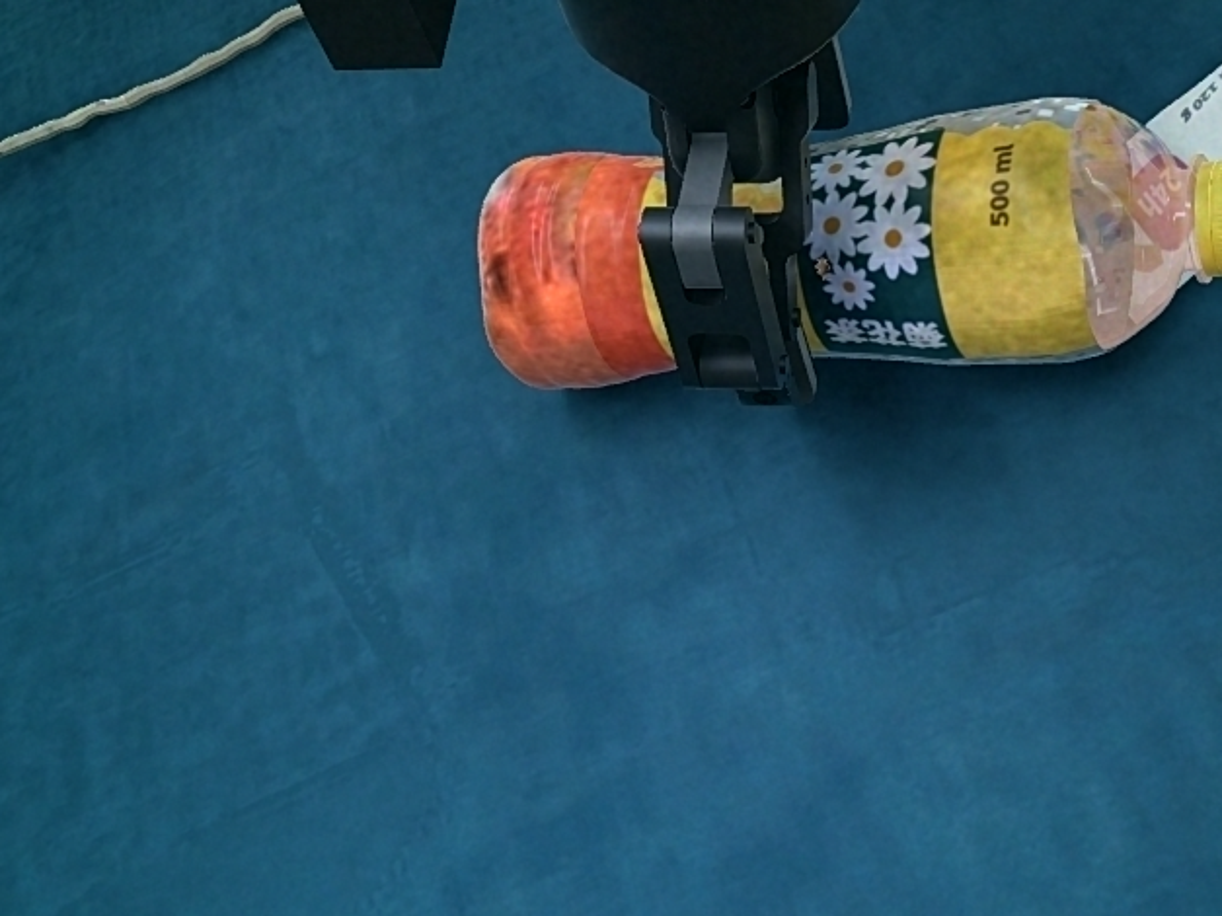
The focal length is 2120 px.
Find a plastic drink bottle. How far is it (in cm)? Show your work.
Position in the image: (1061, 238)
Edges: (998, 105), (1006, 364)
Size in pixels = √((1006 − 998)² + (364 − 105)²) = 259 px
Actual size ≈ 6.6 cm
Depth = focal length × actual size ÷ size in pixels = 2120 × 6.6 ÷ 259 = 54.0 cm
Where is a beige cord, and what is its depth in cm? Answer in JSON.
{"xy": [209, 61], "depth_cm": 76.2}
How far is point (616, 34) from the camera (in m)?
0.465
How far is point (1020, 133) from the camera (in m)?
0.532
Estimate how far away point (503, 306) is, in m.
0.589
